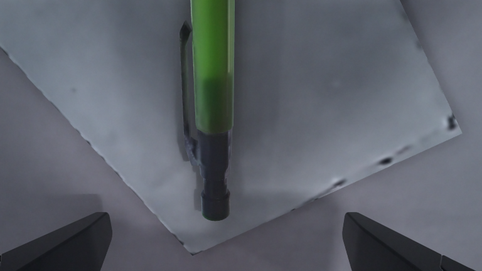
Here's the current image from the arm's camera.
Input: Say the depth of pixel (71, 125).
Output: 12.4 cm
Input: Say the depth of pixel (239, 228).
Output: 14.3 cm
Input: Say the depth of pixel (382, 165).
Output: 13.0 cm
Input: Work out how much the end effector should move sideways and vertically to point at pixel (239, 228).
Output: Right by 0.4 cm / down by 1.7 cm
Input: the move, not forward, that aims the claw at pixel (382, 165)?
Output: Right by 5.6 cm / up by 1.2 cm
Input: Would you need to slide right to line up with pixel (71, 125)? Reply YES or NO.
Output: NO
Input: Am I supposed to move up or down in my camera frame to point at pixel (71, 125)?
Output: Up
